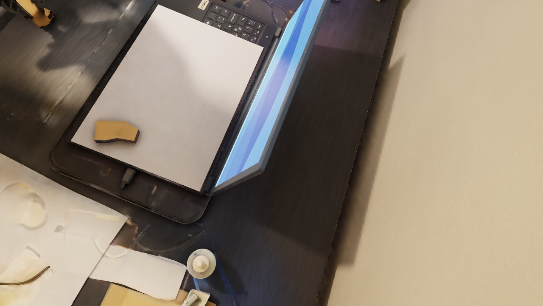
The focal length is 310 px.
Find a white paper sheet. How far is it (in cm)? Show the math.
Pixel: (180, 98)
Endpoints: (115, 71), (230, 122)
Apparent size = √((230 - 115)² + (122 - 71)²) = 126 px
True size ≈ 21.2 cm
Distance from the camera = focal length · true size / apparent size = 310 · 21.2 / 126 = 52.2 cm
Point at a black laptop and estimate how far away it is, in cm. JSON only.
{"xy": [265, 83], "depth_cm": 49.2}
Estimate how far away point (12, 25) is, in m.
0.554
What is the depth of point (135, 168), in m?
0.485
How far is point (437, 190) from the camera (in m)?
0.361
